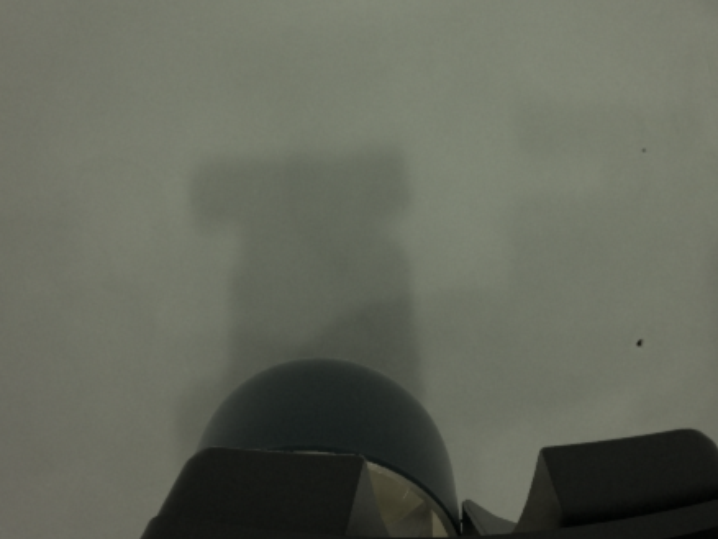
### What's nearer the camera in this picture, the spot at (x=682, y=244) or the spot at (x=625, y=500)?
the spot at (x=625, y=500)

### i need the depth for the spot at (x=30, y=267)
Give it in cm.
roughly 23.2 centimeters

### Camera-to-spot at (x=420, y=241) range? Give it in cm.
roughly 23.4 centimeters

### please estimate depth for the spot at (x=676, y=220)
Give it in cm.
roughly 23.6 centimeters

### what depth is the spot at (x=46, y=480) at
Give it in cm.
roughly 24.3 centimeters

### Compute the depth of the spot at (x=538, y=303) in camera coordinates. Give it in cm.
roughly 23.8 centimeters

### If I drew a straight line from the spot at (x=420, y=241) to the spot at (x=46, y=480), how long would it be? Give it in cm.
roughly 26.1 centimeters

